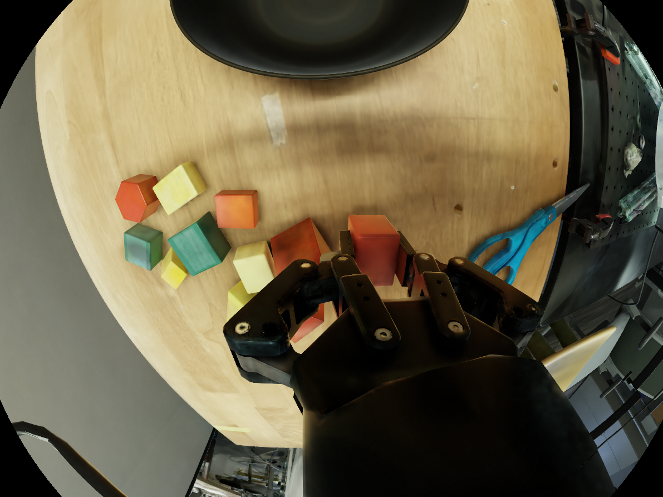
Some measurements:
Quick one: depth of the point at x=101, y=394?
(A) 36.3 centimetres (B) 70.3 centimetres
(A)
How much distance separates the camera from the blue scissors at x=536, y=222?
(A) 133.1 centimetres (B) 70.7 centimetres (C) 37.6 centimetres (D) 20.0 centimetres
(D)
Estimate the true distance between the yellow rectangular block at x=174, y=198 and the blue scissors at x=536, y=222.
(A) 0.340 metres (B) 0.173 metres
(A)
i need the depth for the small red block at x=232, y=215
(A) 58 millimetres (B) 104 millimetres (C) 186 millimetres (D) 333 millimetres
(C)
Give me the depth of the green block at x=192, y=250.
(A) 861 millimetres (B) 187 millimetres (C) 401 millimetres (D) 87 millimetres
(B)
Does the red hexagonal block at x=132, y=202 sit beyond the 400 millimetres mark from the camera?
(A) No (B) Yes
(A)
